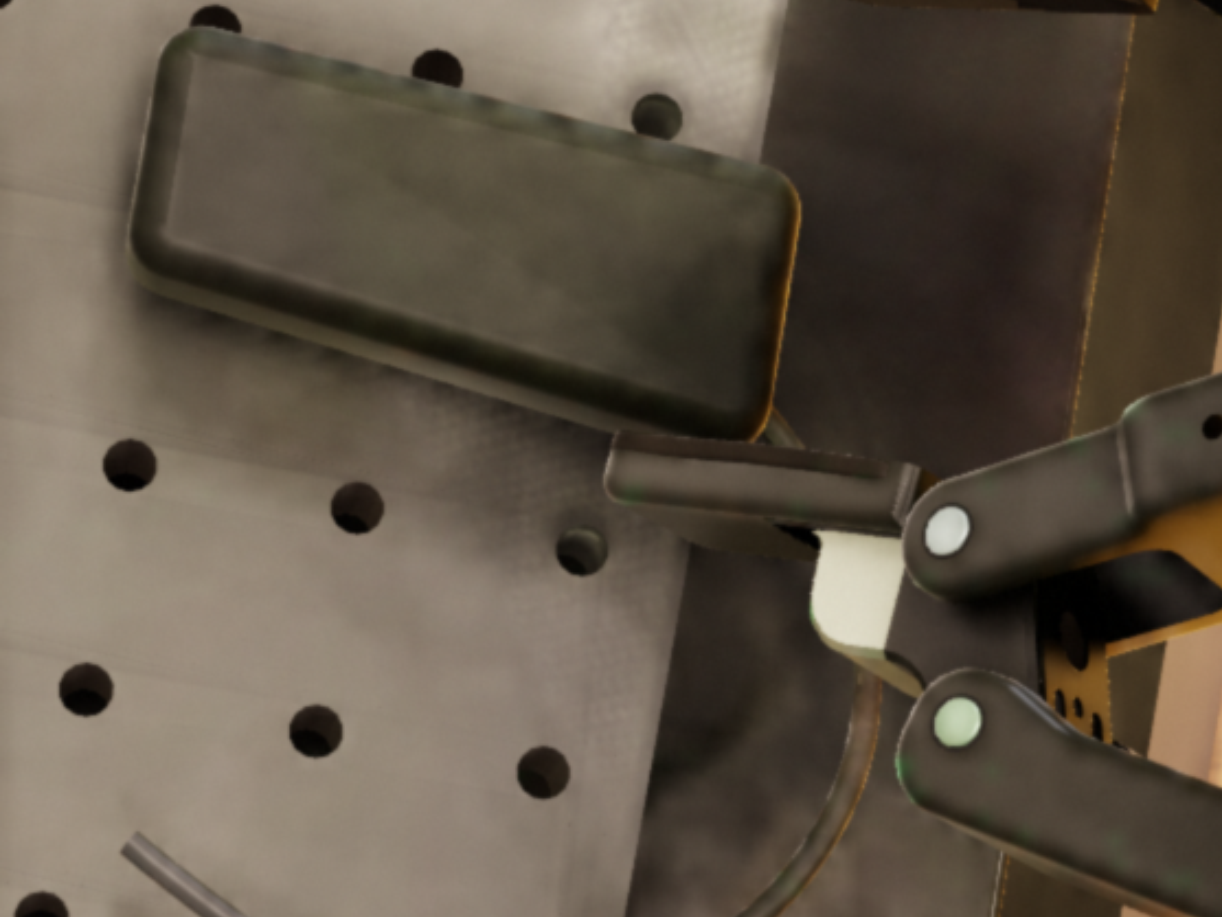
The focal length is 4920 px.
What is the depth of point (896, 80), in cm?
57.6
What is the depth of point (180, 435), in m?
0.534
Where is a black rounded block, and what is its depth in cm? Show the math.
Position in the image: (323, 154)
Edge pixels: (138, 161), (782, 322)
Apparent span = √((782 − 138)² + (322 − 161)²) = 664 px
Actual span ≈ 7.1 cm
Distance = focal length × actual span / apparent span = 4920 × 7.1 / 664 = 52.6 cm
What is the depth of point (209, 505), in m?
0.533
